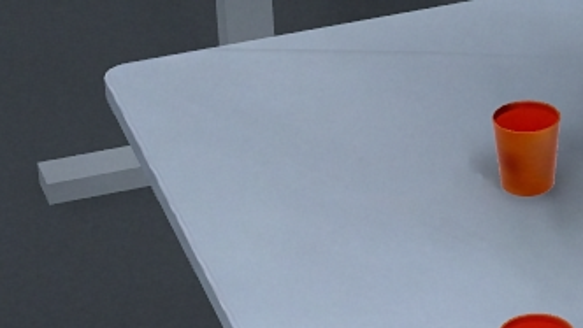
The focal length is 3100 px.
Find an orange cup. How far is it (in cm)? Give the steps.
Position in the image: (518, 149)
Edges: (525, 100), (525, 196)
Span in pixels = 196 - 100 = 96 px
Real span ~ 9.8 cm
Distance from the camera = focal length * real span / span in pixels = 3100 * 9.8 / 96 = 316.5 cm
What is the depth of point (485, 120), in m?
3.26
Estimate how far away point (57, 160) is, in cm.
461.2
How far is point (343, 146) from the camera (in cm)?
323.5
